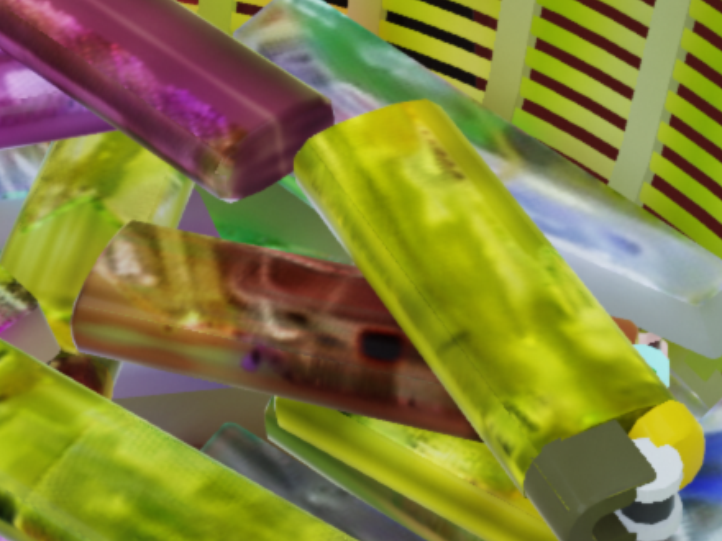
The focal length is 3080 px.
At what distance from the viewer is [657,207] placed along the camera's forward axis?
430mm

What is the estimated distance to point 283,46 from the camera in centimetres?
44.0

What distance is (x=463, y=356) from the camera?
0.37 m

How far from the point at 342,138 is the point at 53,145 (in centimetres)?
5.9

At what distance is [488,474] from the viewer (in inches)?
15.04

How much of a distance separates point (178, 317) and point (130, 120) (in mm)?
36

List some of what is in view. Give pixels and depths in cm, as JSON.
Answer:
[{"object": "yellow lighter", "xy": [71, 495], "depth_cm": 35.5}, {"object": "purple lighter", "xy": [104, 17], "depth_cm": 42.6}]

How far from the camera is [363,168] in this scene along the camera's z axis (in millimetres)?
394

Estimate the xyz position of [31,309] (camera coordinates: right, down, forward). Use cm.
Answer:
(-4.3, 0.5, 39.8)

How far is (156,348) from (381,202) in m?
0.03

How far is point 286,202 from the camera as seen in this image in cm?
45.5

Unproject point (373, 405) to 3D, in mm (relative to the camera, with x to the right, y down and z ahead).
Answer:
(2, 17, 384)

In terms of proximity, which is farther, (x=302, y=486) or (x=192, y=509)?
(x=302, y=486)

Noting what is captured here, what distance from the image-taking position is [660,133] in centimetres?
42.7

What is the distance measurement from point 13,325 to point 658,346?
0.279 ft

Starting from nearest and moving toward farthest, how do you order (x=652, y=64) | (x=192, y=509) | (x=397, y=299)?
(x=192, y=509) → (x=397, y=299) → (x=652, y=64)

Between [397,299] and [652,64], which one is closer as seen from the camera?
[397,299]

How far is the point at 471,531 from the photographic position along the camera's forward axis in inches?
15.13
